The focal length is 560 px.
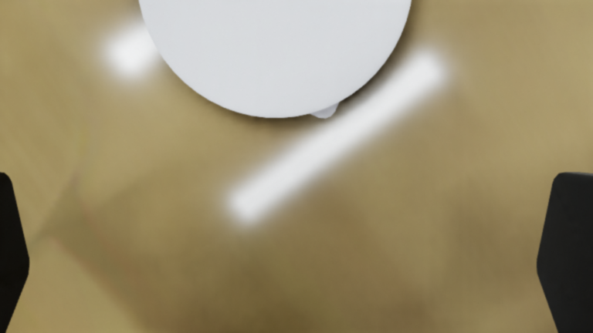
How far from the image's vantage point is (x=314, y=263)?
127mm

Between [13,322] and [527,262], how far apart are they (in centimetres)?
11.8

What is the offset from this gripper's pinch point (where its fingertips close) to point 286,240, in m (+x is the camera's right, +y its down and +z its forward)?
(-0.001, 0.010, 0.055)

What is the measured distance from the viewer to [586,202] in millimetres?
61

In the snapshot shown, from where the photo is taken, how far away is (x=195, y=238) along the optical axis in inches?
4.95

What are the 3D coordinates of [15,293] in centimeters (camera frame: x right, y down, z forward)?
(-3.5, 1.6, 6.9)

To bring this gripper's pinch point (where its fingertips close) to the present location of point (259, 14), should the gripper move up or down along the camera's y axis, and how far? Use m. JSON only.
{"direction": "up", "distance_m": 0.037}

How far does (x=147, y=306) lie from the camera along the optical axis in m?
0.128

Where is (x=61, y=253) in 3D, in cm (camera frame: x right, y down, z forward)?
(-5.3, 1.9, 12.6)

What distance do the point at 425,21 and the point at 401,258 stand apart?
52 mm

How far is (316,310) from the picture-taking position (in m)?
0.129

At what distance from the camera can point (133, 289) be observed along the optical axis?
0.419ft

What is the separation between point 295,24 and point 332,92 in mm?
15

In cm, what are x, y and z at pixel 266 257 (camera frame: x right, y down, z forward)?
(-0.7, 2.1, 12.7)

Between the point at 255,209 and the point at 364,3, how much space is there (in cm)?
4.9

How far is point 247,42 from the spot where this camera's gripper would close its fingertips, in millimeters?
52

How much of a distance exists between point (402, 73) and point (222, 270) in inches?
2.32

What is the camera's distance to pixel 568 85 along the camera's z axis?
4.74 inches

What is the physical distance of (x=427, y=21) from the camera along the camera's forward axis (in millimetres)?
118

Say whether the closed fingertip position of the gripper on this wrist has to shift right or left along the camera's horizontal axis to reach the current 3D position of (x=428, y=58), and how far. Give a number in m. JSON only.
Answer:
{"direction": "right", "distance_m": 0.030}

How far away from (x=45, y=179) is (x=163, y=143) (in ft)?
0.090

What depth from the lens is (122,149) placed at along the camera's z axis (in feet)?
0.402
